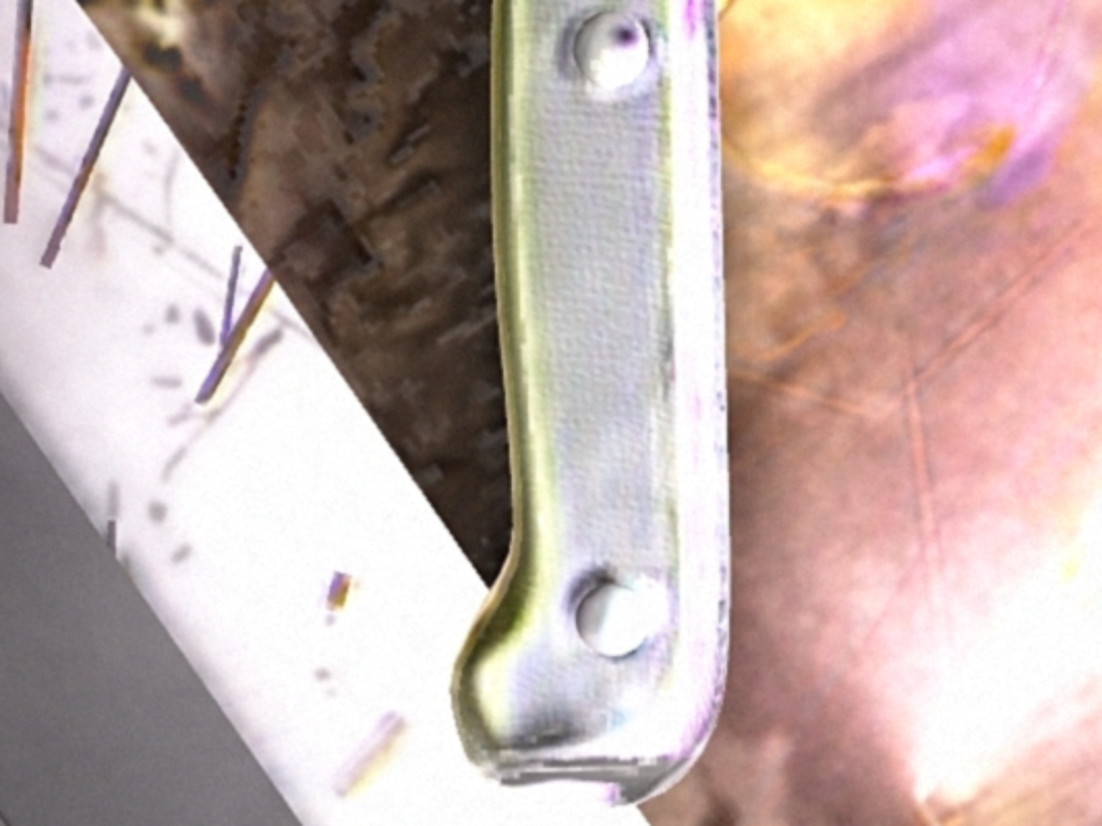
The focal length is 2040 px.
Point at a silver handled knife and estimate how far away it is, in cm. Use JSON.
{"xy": [634, 675], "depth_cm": 16.5}
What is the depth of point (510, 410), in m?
0.165
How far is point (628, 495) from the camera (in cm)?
16.4
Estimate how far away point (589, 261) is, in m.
0.162
